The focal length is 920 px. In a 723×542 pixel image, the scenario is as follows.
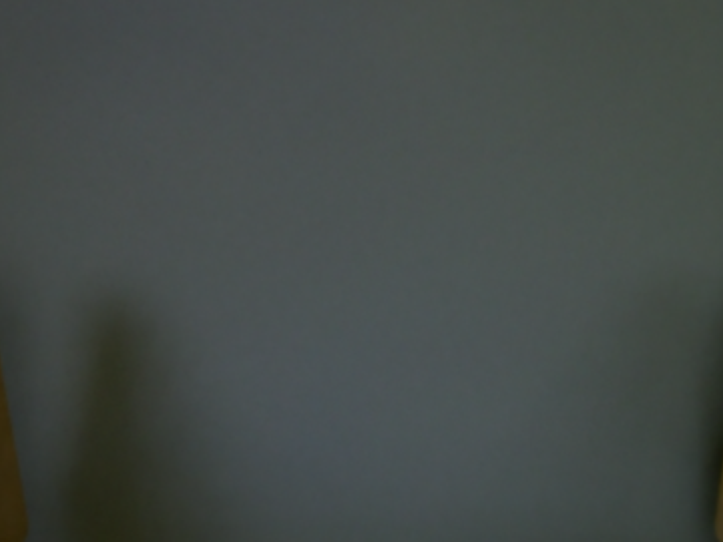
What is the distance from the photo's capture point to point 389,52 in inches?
3.52

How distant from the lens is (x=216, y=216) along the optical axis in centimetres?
9.0

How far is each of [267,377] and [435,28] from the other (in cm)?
3.7

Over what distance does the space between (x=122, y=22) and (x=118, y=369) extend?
0.035 meters

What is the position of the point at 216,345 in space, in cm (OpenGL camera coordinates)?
(-1.4, -0.7, -8.9)

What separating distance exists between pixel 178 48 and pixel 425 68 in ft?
0.082

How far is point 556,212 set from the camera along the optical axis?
0.281 feet

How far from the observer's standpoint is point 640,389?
0.272ft

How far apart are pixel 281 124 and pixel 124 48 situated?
1.8 centimetres

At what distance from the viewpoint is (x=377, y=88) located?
0.293ft

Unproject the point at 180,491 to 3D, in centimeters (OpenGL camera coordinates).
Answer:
(-1.7, -2.1, -8.8)

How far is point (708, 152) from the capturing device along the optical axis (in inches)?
3.31

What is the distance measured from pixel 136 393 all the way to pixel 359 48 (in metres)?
0.040

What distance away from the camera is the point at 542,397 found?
84 millimetres

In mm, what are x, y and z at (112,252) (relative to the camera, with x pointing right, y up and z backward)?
(-25, 2, -91)

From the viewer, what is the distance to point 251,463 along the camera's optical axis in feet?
0.286

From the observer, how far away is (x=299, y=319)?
0.088m
